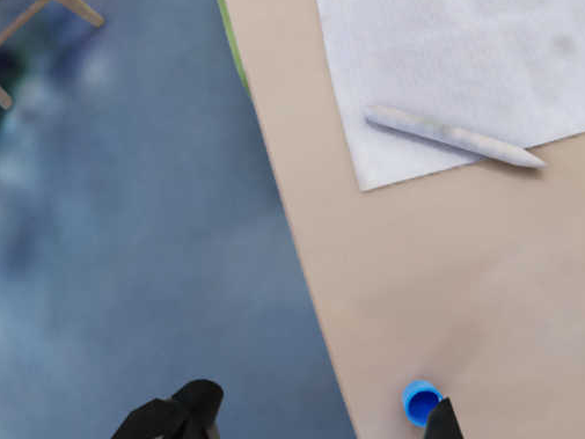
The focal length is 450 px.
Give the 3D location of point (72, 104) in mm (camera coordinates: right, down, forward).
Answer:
(-700, -366, 1292)

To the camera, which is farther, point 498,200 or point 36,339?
point 36,339

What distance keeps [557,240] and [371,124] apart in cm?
15.9

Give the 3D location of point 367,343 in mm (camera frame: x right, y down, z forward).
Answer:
(50, 83, 292)

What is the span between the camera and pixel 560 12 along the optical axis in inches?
12.39

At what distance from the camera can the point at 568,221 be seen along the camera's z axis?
0.926ft

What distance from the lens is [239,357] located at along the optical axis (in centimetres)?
103.8

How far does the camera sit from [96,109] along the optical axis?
4.155 feet

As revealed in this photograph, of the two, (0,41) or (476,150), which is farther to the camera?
(0,41)

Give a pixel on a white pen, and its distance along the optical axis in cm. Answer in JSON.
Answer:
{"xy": [527, 159], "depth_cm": 28.5}

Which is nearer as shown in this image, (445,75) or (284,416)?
(445,75)

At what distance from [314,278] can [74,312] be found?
1.06 meters

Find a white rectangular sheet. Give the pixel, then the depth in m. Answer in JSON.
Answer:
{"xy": [489, 37], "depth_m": 0.320}

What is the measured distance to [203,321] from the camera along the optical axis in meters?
1.07

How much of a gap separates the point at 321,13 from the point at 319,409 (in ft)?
2.88

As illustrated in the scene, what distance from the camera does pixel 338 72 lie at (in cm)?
33.5

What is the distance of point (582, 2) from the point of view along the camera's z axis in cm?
31.3

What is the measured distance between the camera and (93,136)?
49.12 inches

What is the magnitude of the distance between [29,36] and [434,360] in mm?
1761
